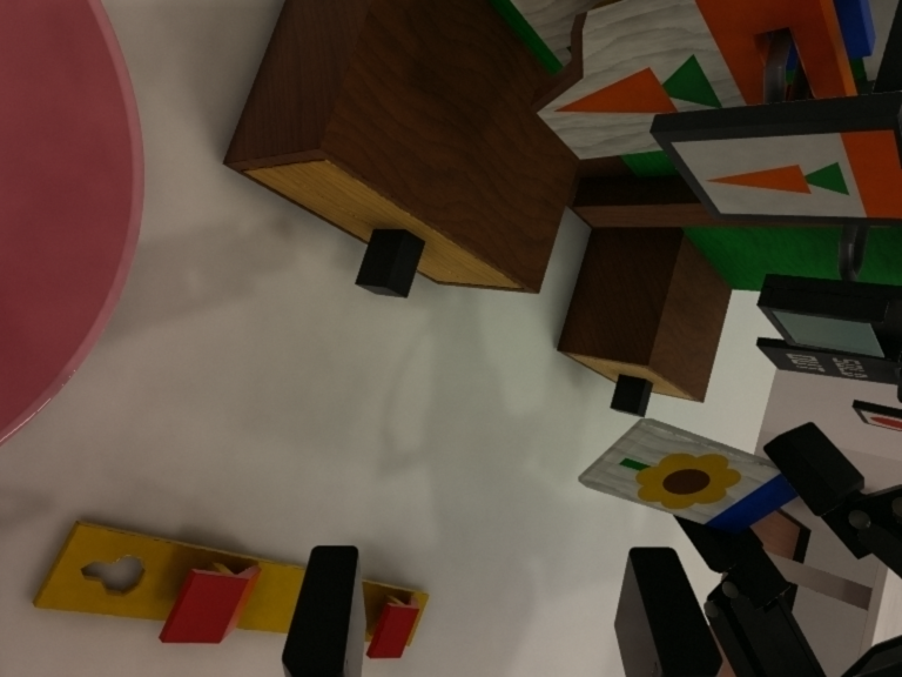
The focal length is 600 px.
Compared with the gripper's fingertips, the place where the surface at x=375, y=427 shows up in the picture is higher.
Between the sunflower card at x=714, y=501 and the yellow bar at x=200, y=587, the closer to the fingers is the sunflower card.
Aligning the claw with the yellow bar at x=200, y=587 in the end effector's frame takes 9.4 cm left and 9.6 cm down.
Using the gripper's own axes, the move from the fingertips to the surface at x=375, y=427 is 4.3 cm left, 9.8 cm down and 17.3 cm forward.
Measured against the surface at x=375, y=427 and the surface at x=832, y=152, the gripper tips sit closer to the surface at x=832, y=152.
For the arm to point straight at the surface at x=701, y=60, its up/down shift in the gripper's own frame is 7.1 cm up.
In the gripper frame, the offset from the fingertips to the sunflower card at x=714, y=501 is 6.6 cm right, 3.8 cm down and 6.0 cm forward.
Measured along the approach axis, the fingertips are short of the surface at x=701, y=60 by 7.5 cm.
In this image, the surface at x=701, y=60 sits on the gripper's right.
